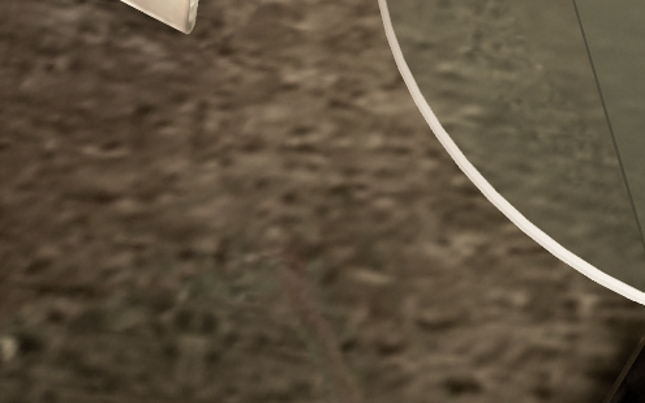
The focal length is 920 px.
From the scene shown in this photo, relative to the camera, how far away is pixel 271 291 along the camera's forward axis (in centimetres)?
18.1

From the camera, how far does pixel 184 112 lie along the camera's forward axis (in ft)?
0.637

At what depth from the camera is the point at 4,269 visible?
16.8 cm

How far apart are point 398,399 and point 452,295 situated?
0.086ft

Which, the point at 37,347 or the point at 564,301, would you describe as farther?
the point at 564,301

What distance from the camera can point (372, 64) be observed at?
214 mm

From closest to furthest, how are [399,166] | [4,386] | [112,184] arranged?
[4,386]
[112,184]
[399,166]

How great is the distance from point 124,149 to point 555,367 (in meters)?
0.099

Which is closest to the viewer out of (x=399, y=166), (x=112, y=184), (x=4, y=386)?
(x=4, y=386)

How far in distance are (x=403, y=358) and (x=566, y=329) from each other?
1.51 inches

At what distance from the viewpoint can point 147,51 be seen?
0.652 ft

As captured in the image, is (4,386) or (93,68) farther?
(93,68)

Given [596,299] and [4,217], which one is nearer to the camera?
[4,217]

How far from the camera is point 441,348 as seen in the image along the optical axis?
185 millimetres

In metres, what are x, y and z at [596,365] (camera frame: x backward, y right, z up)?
(-0.193, 0.058, -0.035)

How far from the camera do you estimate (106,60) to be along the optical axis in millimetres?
195

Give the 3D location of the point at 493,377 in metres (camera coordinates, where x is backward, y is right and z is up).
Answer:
(-0.185, 0.034, -0.035)

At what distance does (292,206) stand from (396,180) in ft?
0.083

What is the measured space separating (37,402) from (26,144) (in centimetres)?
5.1

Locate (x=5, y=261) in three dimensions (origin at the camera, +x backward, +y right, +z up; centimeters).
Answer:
(-16.9, -5.7, -1.1)

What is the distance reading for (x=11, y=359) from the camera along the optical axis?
16.2cm

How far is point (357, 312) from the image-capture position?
18.4 centimetres

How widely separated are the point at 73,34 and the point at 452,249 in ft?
0.302
